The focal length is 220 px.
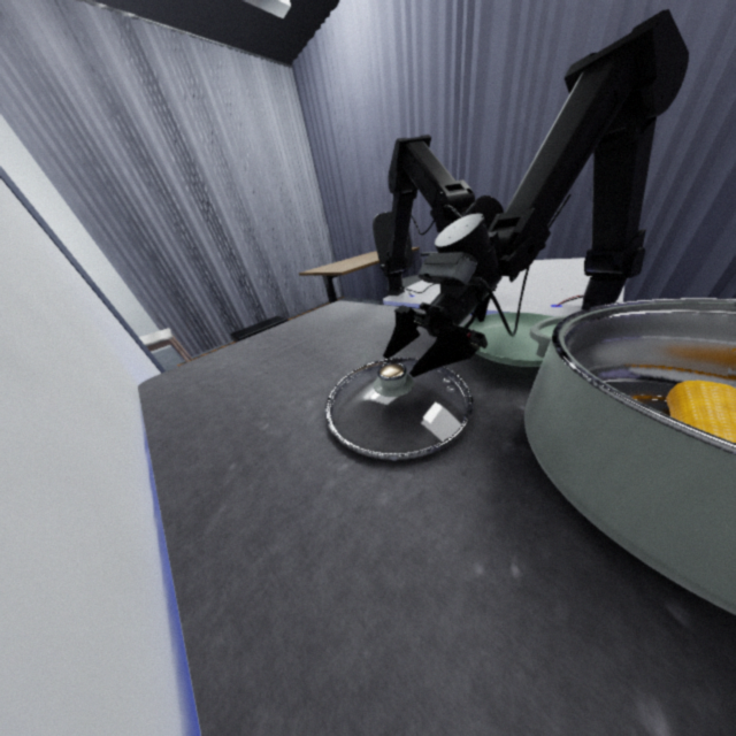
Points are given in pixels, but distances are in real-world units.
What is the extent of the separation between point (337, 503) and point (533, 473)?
0.216 m

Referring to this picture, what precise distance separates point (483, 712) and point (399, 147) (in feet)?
2.754

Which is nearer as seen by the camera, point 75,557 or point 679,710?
point 679,710

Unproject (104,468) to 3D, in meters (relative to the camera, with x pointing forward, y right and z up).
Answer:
(0.254, -0.310, -0.118)

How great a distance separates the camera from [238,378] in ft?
1.708

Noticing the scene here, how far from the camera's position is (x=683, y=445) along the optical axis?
11.4 centimetres

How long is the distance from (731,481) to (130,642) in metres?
0.382

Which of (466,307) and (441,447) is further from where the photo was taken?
(466,307)

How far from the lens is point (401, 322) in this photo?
35.9 cm

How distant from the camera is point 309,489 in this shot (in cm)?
26.0

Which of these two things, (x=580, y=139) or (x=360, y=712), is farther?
(x=580, y=139)

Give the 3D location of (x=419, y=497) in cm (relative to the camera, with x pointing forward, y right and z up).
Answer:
(23.3, 5.5, -13.9)

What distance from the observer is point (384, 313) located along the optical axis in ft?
2.428

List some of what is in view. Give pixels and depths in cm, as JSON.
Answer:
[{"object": "clear glass lid", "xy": [421, 411], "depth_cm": 29.9}]

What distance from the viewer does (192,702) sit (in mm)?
170

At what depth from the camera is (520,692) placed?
13.1 centimetres

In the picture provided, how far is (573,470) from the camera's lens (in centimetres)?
17.5

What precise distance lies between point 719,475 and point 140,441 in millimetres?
656
